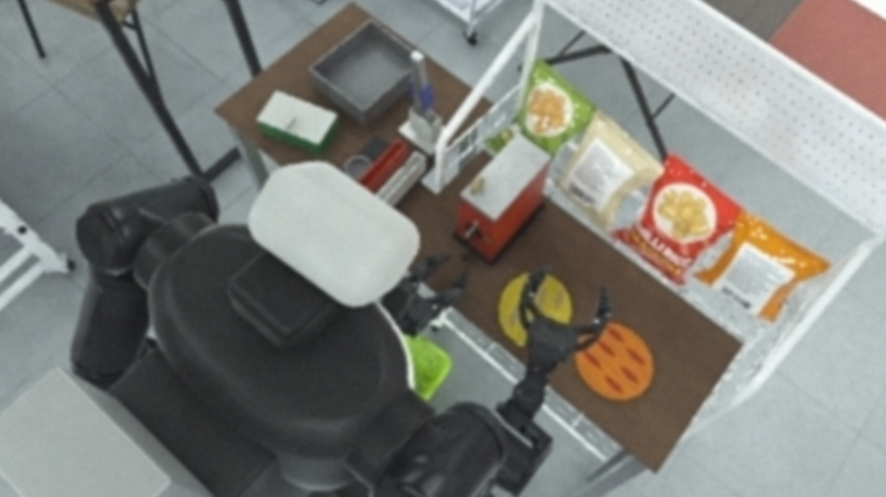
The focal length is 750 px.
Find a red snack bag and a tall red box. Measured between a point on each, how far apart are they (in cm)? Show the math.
Red snack bag: at (679, 196), depth ≈ 138.4 cm
Tall red box: at (506, 208), depth ≈ 129.5 cm
Gap across the image ≈ 31.7 cm
Depth gap = 138.4 - 129.5 = 8.9 cm
Distance = √(gap across the image² + depth gap²) = √(31.7² + 8.9²) = 32.9 cm
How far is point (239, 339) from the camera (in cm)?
76.7
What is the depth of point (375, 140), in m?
1.54
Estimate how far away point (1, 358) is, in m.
2.15
